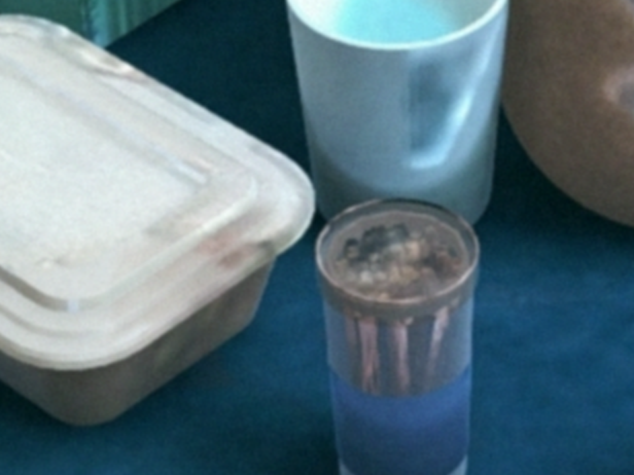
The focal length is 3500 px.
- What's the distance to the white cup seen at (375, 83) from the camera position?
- 121 centimetres
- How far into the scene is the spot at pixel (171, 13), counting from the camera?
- 140 centimetres
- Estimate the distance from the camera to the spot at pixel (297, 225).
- 120 centimetres
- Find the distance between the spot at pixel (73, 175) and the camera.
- 122 centimetres
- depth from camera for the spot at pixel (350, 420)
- 115 centimetres
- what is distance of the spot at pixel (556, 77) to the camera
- 123 centimetres
